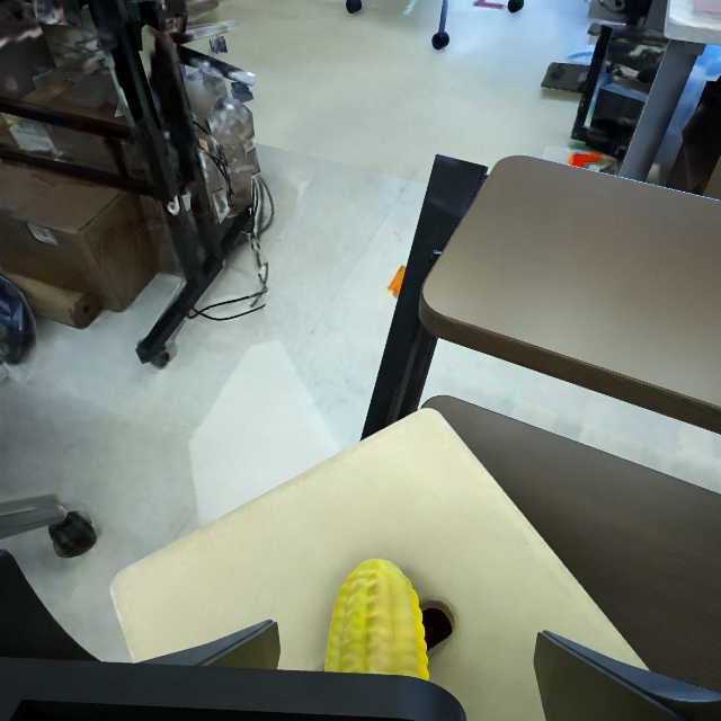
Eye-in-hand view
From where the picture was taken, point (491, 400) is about 125 centimetres away.
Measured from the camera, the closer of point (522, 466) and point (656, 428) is point (522, 466).
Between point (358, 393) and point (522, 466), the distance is 90 centimetres.
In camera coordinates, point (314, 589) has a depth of 22 centimetres.
